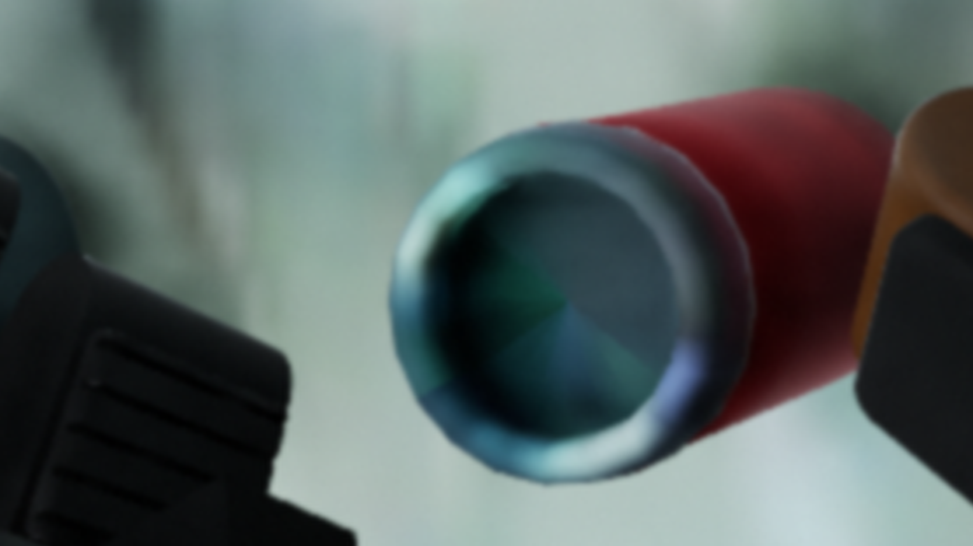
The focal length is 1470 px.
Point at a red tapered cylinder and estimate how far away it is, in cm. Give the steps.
Location: (537, 246)
Edges: (622, 112), (678, 450)
Span in pixels = √((678 − 622)² + (450 − 112)²) = 343 px
True span ≈ 3.1 cm
Depth = focal length × true span ÷ span in pixels = 1470 × 3.1 ÷ 343 = 13.3 cm
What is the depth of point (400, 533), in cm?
23.3
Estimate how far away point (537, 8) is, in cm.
22.2
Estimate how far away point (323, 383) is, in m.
0.238
